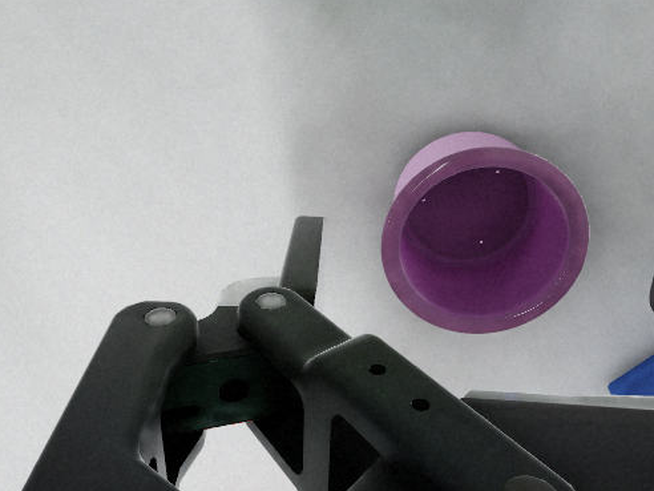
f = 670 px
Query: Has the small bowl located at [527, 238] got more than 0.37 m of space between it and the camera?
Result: no
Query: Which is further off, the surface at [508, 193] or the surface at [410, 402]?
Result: the surface at [508, 193]
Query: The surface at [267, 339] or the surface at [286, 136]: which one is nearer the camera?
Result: the surface at [267, 339]
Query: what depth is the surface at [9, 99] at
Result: ~0.218 m
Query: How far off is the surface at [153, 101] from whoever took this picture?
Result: ~0.217 m
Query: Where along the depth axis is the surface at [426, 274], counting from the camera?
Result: ~0.219 m
